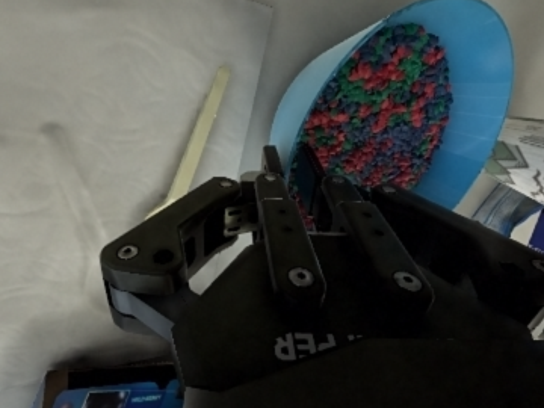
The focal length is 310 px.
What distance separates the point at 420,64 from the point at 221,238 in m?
0.168

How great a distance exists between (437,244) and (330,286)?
2.06 inches

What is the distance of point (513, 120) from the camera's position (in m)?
0.325

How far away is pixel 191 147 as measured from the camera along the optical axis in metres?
0.181

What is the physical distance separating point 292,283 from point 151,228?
0.045 m

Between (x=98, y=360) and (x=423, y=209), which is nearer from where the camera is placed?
(x=423, y=209)

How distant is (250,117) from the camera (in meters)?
0.200

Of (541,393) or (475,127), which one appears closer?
(541,393)

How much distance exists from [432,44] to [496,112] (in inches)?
2.82

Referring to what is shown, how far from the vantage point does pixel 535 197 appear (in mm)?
315

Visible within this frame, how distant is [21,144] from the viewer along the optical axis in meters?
0.139

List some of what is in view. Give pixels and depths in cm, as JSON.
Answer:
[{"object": "white rectangular sheet", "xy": [37, 153], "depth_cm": 14.4}, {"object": "cream plastic spoon", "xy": [203, 123], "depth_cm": 17.9}, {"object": "blue bowl", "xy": [482, 35], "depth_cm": 18.8}]

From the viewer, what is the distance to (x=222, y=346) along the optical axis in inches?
2.58

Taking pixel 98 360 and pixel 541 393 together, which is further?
pixel 98 360

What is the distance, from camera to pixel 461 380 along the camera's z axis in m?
0.041

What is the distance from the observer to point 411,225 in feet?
0.423

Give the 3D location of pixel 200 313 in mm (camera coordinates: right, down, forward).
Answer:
(-18, 25, 71)

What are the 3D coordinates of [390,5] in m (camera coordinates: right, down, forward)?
(0.079, -0.140, 0.215)
